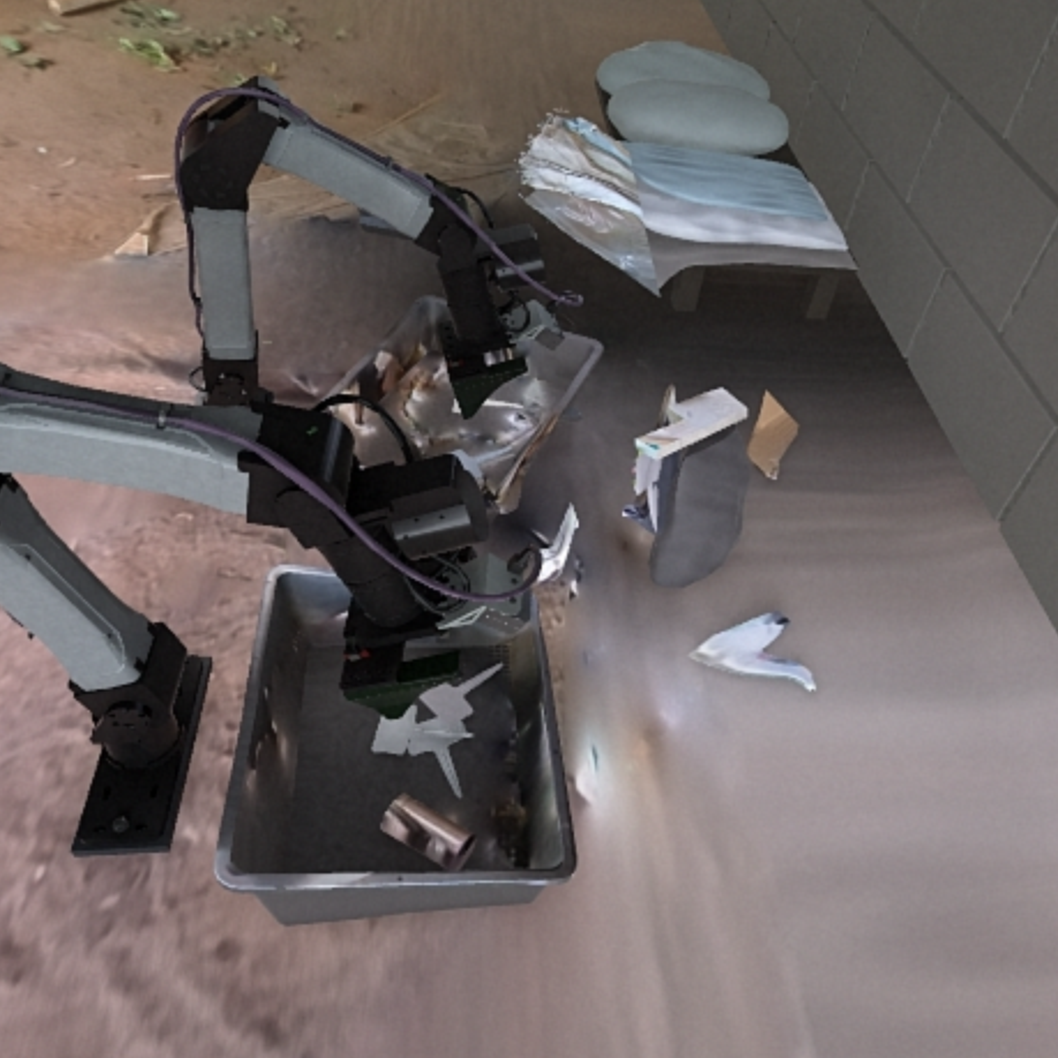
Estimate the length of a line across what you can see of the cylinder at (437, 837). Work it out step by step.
Real span ≈ 8.8 cm
Edges: (390, 809), (470, 857)
Span in the image = √((470 - 390)² + (857 - 809)²) = 93 px
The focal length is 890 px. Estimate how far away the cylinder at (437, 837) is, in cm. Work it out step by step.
Distance from the camera = focal length × real span / span in the image = 890 × 8.8 / 93 = 84.2 cm
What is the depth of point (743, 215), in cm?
150.2
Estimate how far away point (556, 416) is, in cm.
120.4
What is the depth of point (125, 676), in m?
0.740
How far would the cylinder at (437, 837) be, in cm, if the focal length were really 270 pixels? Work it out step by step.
Distance from the camera = focal length × real span / span in the image = 270 × 8.8 / 93 = 25.5 cm
